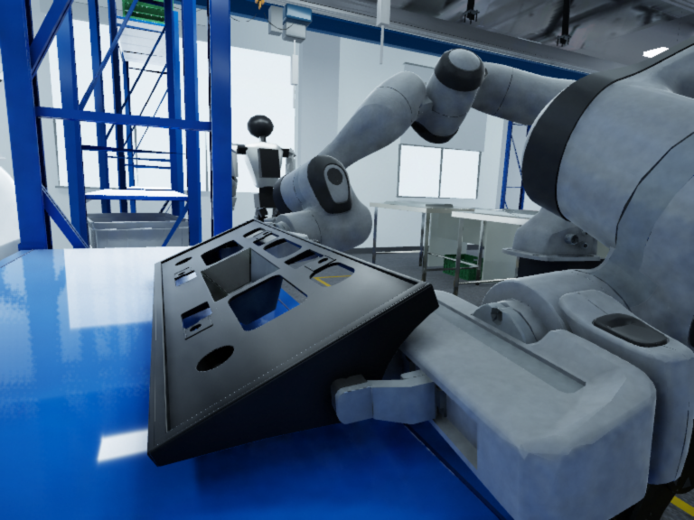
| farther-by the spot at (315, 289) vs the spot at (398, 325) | 70 mm |
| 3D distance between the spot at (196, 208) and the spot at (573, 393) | 1529 mm |
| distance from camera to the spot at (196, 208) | 1532 mm |
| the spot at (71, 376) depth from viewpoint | 303 mm |
